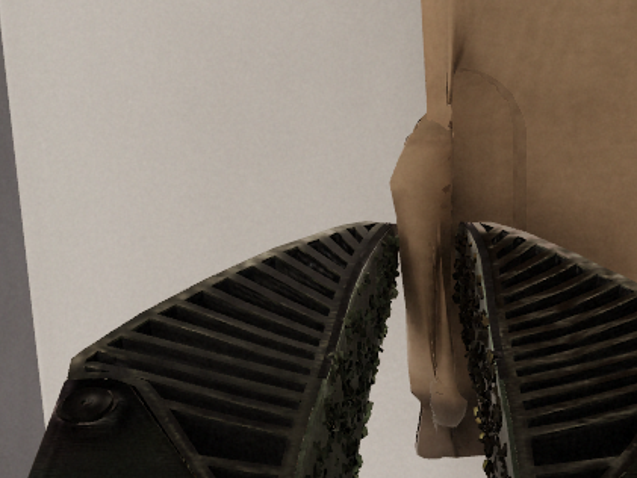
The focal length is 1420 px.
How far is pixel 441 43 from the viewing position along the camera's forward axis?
190mm

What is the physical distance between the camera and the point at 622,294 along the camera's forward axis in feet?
0.54

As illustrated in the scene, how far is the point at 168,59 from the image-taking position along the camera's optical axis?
30.9 cm

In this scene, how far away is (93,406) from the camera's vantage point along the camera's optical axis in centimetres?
14.2

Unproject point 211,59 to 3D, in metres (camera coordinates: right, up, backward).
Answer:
(-0.023, 0.038, -0.302)

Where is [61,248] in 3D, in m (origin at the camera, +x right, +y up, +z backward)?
(-0.058, -0.002, -0.332)

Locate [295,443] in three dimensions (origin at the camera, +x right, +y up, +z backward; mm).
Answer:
(-2, -19, -136)

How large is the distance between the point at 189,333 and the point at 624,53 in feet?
0.24

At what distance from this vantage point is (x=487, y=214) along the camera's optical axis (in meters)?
0.19

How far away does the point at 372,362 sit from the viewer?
0.18m

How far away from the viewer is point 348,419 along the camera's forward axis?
161 mm

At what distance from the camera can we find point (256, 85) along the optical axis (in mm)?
296

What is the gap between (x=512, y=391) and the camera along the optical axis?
5.54 inches
